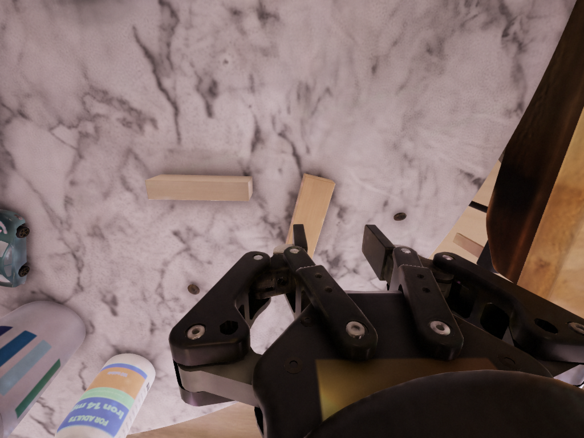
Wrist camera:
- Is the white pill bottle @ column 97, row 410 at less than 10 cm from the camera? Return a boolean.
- false
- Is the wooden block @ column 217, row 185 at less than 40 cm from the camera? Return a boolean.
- true
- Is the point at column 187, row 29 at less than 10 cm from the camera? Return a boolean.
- false
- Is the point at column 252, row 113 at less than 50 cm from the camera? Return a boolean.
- true
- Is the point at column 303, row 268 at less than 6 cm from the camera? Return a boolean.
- false
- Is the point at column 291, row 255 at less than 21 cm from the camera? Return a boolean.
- true
